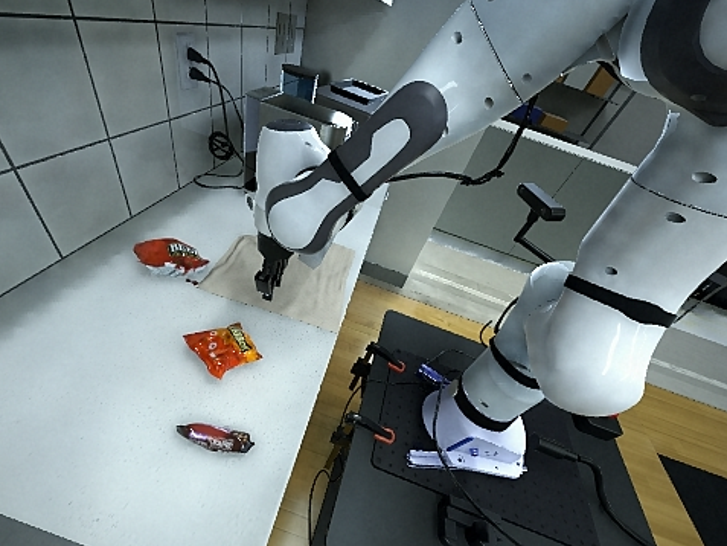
Which one is closer to the lens, the red snack bag near column 176, row 255 or the spot at pixel column 393, row 3, in this image?
Answer:
the red snack bag near column 176, row 255
Could you figure out which of the orange snack bag near column 224, row 348 and the brown chocolate bar near column 243, row 441 is farther away?
Answer:
the orange snack bag
Distance of the spot at pixel column 552, row 209 from the lens? Roughly is fine.
Answer:
roughly 67 cm
What's the depth to the spot at pixel column 105, row 179? Roughly is fine.
Answer:
roughly 66 cm
how far is it the orange snack bag near column 224, row 348 to the brown chocolate bar near column 243, row 441
Roughly is fine.
Answer:
roughly 17 cm
Distance of the spot at pixel column 496, row 96 from the lens? Roughly is fine.
Answer:
roughly 31 cm
What's the as-the-crow-flies distance from the red snack bag near column 176, row 255 to the spot at pixel column 666, row 240? Roughly is fine.
Answer:
roughly 78 cm
